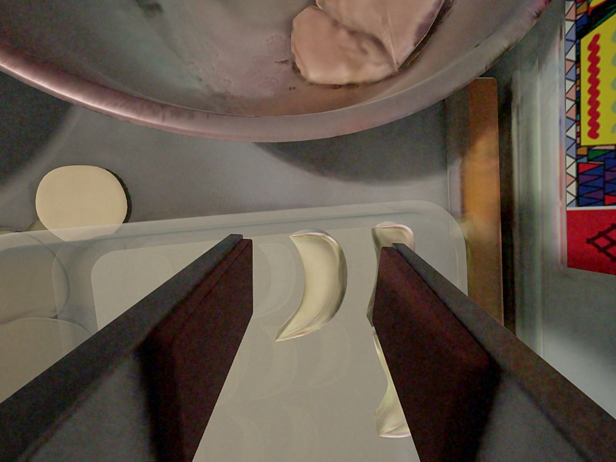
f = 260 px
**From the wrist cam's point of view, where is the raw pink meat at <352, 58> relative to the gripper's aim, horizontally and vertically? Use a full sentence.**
For a straight-on approach to the raw pink meat at <352, 58>, shift the end effector 0.9 inches right and 3.8 inches up.

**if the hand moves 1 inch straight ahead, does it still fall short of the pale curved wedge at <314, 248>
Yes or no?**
yes

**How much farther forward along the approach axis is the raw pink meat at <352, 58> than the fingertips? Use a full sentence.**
The gripper's remaining advance to be level with the raw pink meat at <352, 58> is 5.1 inches.

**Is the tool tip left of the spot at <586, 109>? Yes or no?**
yes

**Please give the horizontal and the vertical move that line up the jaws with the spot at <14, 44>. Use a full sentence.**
To center the spot at <14, 44> on the tool axis, the gripper moves 3.7 inches left and 2.7 inches up.

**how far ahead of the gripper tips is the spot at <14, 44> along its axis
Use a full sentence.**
The fingertips would draw even with the spot at <14, 44> after a forward move of 0.9 inches.

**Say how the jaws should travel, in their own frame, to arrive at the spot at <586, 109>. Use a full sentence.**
The fingertips will meet the spot at <586, 109> after a gripper-frame move of 6.6 inches right, 2.5 inches up and 4.4 inches forward.

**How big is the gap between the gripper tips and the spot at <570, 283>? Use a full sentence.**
The gap from the gripper tips to the spot at <570, 283> is around 8.3 inches.

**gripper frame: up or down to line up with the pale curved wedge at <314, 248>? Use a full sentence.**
In the gripper's own frame, the vertical direction toward the pale curved wedge at <314, 248> is down.

